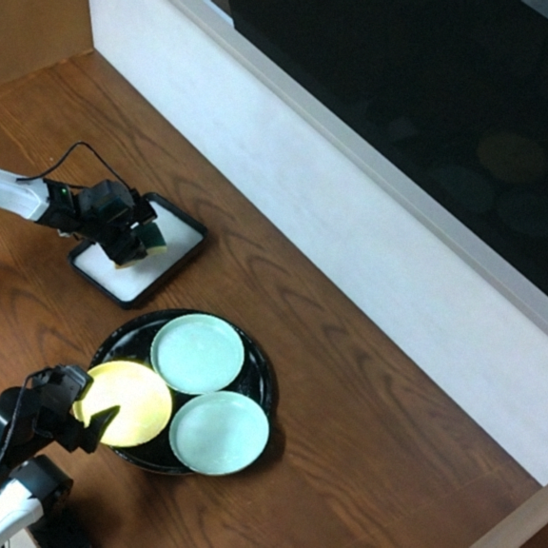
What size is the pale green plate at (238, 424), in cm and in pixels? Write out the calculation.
Physical span ~ 18.5 cm
Opposite edges: (169, 433), (268, 433)
Span in pixels = 268 - 169 = 99 px
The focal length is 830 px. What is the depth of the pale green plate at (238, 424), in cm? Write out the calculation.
Distance = focal length * physical span / span in pixels = 830 * 18.5 / 99 = 155.1 cm
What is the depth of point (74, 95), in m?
2.11
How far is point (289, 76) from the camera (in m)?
1.66
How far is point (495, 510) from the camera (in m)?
1.54
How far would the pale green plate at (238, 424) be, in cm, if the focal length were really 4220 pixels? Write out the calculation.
Distance = focal length * physical span / span in pixels = 4220 * 18.5 / 99 = 788.6 cm
